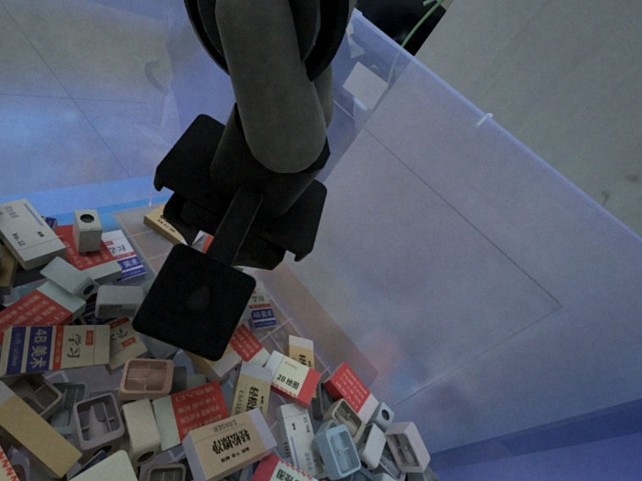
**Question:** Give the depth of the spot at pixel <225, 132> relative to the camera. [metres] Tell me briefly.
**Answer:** The depth is 0.160 m.

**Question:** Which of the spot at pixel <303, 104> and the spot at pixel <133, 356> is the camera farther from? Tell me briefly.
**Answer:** The more distant is the spot at pixel <133, 356>.

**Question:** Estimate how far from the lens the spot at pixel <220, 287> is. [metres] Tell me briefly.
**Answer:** I'd estimate 0.136 m.

